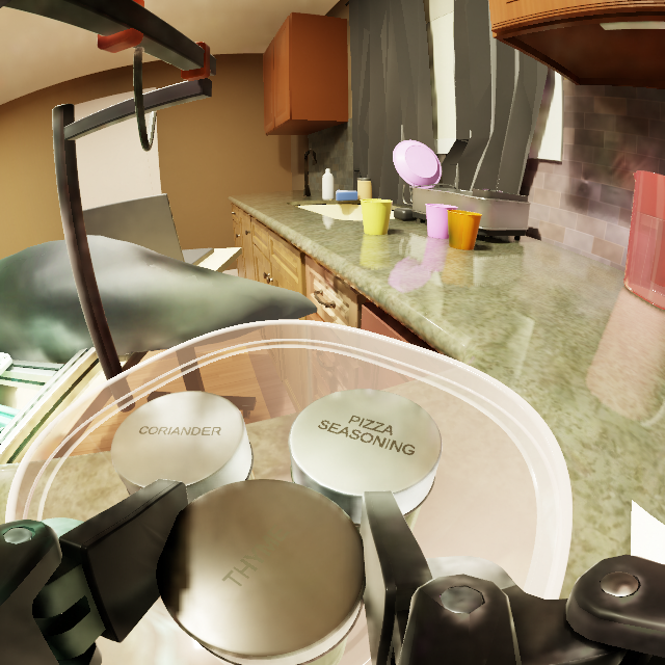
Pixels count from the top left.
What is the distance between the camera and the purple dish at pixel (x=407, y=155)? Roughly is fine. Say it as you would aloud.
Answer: Ninety-five centimetres
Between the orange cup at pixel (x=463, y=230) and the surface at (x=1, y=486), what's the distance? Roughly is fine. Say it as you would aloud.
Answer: Eighty-two centimetres
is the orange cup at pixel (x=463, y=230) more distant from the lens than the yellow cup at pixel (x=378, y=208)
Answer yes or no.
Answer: No
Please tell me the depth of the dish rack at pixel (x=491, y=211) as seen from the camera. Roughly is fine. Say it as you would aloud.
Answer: Seventy-four centimetres
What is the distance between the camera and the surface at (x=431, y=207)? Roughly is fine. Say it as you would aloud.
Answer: Seventy-six centimetres
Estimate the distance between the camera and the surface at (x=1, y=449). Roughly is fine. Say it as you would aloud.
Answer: Twenty-six centimetres
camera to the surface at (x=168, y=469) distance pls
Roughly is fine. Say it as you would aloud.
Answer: Eight centimetres
